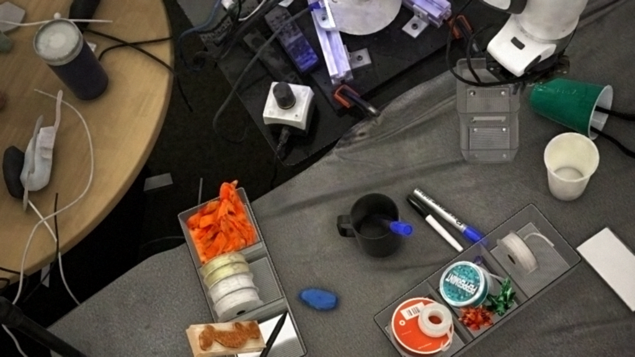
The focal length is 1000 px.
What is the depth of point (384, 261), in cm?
173.4
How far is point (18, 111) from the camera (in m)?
2.001
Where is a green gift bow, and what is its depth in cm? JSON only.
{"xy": [505, 302], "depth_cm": 163.3}
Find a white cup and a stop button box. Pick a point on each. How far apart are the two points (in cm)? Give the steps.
White cup: pixel (568, 176), depth ≈ 173.0 cm
Stop button box: pixel (287, 108), depth ≈ 181.4 cm
Gap in the image plane ≈ 50.3 cm
Depth gap = 181.4 - 173.0 = 8.4 cm
Distance = √(gap in the image plane² + depth gap²) = √(50.3² + 8.4²) = 51.0 cm
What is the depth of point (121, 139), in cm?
193.4
